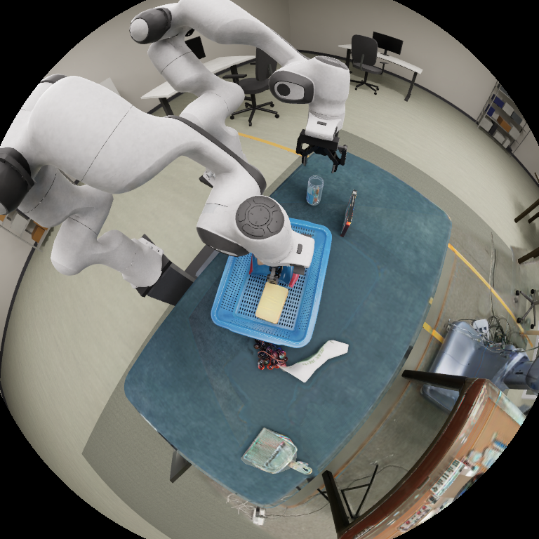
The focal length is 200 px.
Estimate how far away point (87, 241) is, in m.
0.349
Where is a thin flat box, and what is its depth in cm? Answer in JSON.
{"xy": [348, 217], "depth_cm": 57.9}
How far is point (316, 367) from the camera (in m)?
0.518
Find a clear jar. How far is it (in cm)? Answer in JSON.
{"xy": [311, 194], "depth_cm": 65.4}
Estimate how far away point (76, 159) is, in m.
0.116
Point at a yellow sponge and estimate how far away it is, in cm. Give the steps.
Pixel: (276, 302)
Opposite edges: (260, 299), (283, 307)
Span in the image = √((283 - 260)² + (307 - 299)²) = 24 px
Physical span ≈ 7.0 cm
Distance from the camera = focal length · physical span / span in the image = 200 · 7.0 / 24 = 58.3 cm
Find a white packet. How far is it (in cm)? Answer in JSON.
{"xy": [307, 366], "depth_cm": 51.7}
